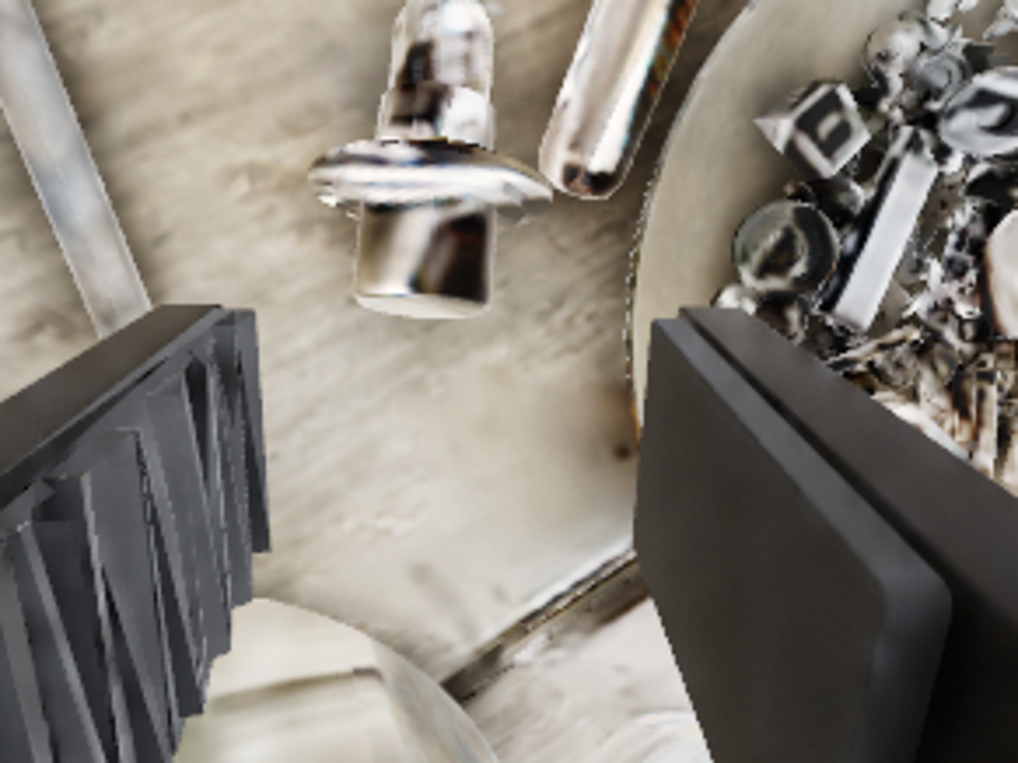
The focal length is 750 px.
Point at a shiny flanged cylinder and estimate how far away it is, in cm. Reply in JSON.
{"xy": [393, 180], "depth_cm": 10.8}
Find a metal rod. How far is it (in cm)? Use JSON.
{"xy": [110, 299], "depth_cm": 11.7}
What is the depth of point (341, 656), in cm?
13.7
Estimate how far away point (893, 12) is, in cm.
15.0
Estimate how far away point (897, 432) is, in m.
0.047
